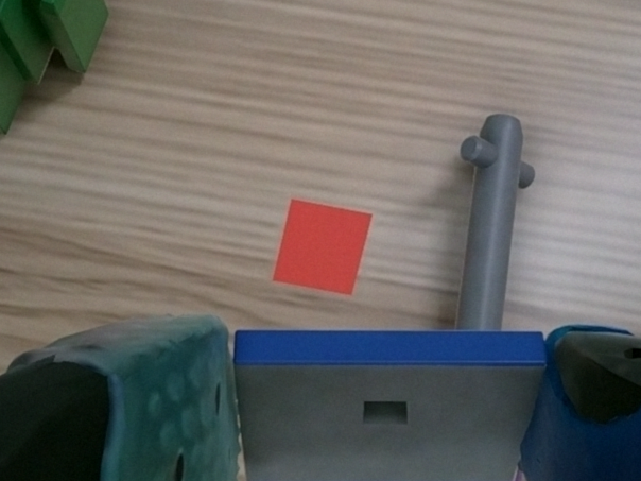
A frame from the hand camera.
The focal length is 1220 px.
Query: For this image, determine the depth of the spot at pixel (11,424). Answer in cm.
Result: around 7.9 cm
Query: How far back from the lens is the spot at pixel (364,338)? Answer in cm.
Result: around 10.2 cm
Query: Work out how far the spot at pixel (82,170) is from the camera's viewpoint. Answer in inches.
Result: around 11.2 in
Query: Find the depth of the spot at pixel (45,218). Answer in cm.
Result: around 28.1 cm
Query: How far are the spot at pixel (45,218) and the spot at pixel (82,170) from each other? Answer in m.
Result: around 0.014 m
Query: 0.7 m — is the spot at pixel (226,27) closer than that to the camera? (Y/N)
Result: Y
